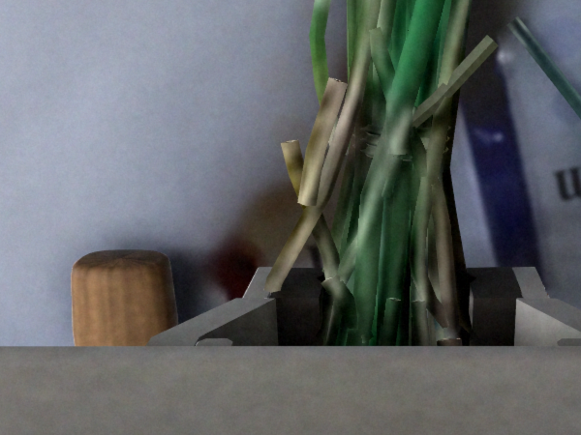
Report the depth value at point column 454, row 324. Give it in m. Around 0.131 metres
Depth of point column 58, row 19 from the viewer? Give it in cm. Around 19.2 centimetres
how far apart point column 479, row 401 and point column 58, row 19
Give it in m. Around 0.160 metres
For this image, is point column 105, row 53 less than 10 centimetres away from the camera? Nope
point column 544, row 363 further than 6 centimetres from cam Yep
